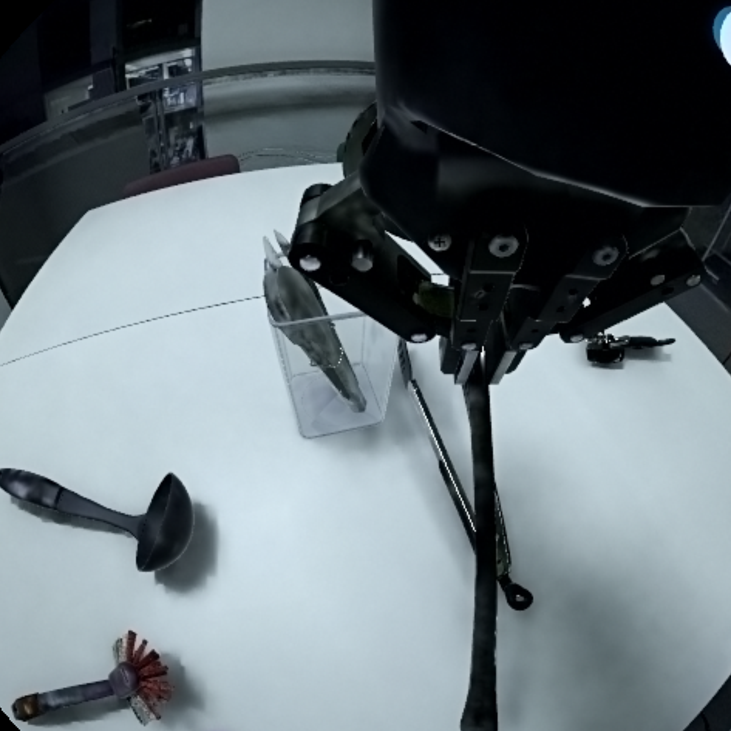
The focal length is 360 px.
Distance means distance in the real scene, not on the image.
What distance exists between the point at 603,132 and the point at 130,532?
40.1 centimetres

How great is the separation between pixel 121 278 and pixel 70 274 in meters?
0.203

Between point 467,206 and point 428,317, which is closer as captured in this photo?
point 467,206

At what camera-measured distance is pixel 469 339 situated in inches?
4.65

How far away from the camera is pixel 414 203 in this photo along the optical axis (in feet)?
0.230

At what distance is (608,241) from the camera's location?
62 millimetres

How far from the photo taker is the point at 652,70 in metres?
0.018

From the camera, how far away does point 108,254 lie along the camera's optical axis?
0.663 metres

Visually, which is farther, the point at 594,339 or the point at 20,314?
the point at 20,314

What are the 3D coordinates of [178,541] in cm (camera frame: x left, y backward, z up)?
(15.6, -24.1, -13.9)

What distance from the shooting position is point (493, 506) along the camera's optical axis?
13.9 cm

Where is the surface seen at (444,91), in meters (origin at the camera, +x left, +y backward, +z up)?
(-0.009, -0.036, 0.036)

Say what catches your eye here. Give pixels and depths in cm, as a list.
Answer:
- black ladle [166,523]: 23.3 cm
- red bristled utensil [142,686]: 15.3 cm
- black can opener [625,342]: 46.6 cm

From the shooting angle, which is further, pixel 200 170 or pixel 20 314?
pixel 200 170

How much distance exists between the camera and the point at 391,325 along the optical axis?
0.370 feet

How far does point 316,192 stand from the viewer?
9.0cm

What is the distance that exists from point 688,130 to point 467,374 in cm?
13.2

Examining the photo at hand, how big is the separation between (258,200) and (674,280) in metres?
0.929
